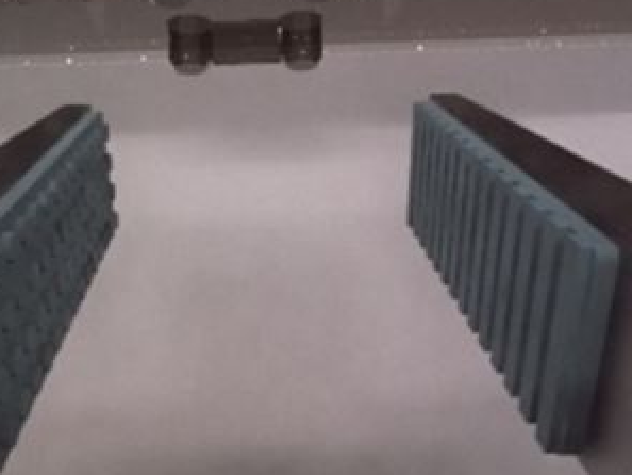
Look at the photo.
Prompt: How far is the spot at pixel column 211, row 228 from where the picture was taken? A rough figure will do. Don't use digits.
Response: sixteen centimetres

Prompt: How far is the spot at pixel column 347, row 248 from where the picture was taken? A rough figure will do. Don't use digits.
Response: sixteen centimetres

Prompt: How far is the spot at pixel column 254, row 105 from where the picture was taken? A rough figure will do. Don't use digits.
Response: sixteen centimetres

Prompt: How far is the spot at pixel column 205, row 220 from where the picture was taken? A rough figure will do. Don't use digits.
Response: sixteen centimetres

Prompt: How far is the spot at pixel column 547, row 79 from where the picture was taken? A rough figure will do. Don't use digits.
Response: seventeen centimetres

